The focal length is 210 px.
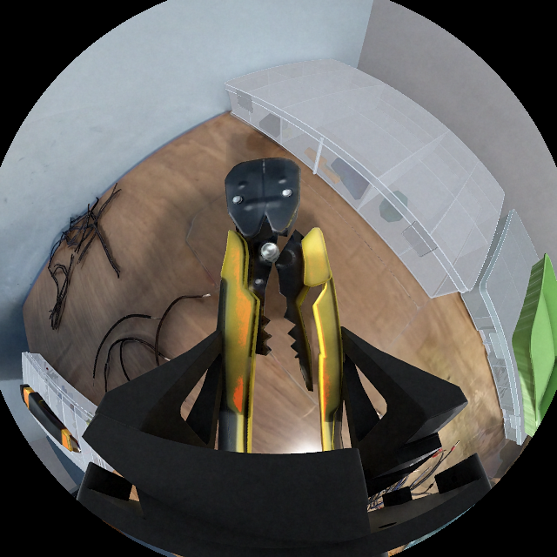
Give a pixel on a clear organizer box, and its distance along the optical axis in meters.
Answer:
(356, 134), 0.150 meters

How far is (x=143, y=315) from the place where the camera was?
0.543 feet

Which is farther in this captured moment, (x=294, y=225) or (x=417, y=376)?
(x=294, y=225)

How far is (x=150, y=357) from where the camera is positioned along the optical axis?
0.523 feet

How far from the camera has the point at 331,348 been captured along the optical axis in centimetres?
9.9

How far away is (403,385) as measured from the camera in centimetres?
4.8

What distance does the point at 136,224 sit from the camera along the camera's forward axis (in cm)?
19.0

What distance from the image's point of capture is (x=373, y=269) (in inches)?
6.99

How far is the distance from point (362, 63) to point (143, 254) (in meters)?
0.52

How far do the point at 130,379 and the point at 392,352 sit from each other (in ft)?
0.84

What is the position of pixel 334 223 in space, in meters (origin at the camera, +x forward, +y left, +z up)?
(0.188, -0.054, 0.053)

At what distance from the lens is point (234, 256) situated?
0.362 feet

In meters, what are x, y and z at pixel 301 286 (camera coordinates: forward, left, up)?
(0.109, -0.012, -0.004)

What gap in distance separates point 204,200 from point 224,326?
0.486ft

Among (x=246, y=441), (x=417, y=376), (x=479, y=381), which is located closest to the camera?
(x=417, y=376)

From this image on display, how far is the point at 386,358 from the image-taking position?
6.7cm

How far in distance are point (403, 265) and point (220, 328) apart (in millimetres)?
176

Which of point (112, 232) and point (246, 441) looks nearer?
point (246, 441)
